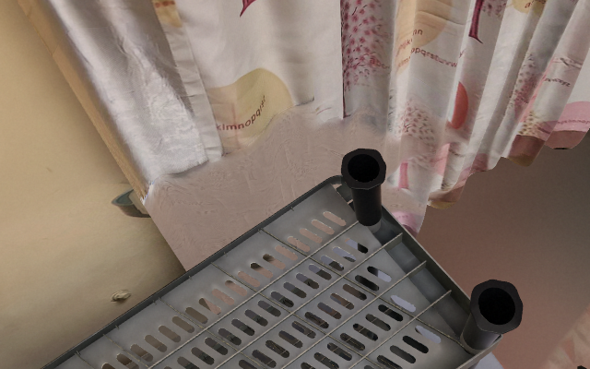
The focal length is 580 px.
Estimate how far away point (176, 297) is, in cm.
66.5
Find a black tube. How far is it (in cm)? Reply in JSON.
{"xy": [487, 313], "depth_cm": 57.9}
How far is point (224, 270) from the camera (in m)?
0.671
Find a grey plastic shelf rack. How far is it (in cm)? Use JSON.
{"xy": [429, 296], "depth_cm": 65.7}
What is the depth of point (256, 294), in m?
0.659
